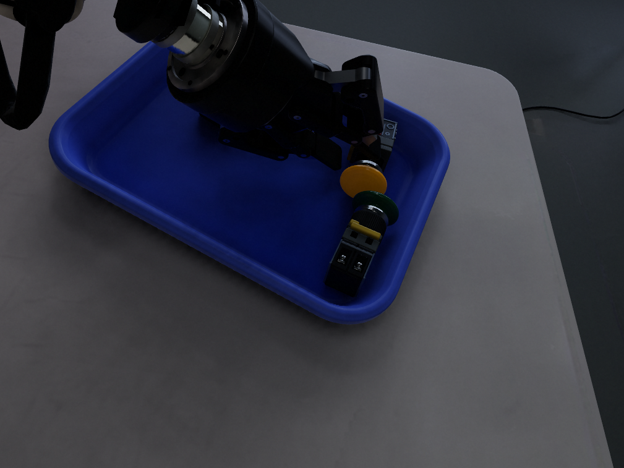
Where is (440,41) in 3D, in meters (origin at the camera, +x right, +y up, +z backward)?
(0.483, 0.727, -1.854)

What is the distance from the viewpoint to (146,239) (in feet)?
1.212

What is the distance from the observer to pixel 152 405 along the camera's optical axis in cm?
31.4

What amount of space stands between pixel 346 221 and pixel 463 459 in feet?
0.624

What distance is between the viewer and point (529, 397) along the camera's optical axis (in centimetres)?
37.5

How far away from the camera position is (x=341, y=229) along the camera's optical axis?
408 millimetres

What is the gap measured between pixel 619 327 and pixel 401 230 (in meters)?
1.245

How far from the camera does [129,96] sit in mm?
413

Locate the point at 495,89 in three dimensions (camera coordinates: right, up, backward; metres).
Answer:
(0.205, 0.162, -0.555)

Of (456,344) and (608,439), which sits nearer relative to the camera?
(456,344)

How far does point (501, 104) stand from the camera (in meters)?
0.545

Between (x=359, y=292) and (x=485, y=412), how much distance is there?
121 mm

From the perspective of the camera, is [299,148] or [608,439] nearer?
[299,148]

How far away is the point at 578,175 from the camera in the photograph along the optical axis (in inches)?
64.45

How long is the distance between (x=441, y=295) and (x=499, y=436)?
106 mm

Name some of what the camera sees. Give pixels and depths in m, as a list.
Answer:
- push button switch [354, 264]: 0.353 m

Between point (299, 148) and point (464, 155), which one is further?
point (464, 155)

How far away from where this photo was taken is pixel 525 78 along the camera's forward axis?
1853mm
